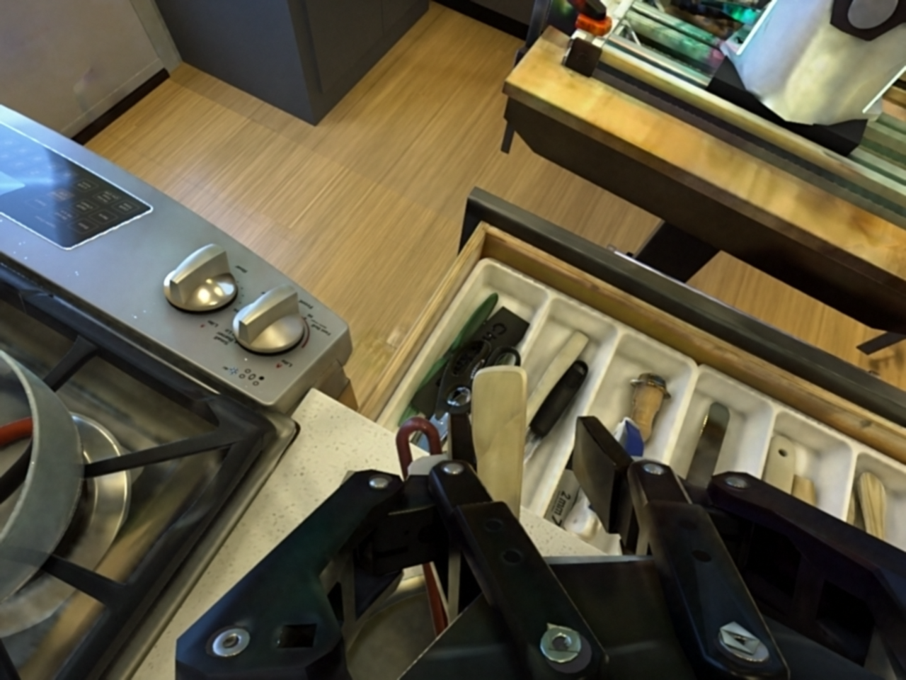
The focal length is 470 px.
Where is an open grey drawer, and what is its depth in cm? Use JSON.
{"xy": [564, 263], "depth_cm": 54.4}
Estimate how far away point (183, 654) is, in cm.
6.7
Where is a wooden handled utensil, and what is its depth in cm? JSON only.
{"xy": [649, 394], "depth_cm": 54.4}
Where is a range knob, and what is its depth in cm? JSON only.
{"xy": [264, 325], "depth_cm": 36.2}
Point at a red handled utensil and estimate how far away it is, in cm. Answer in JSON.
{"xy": [404, 431], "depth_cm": 20.5}
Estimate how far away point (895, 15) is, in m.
0.42
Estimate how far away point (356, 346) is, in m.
1.38
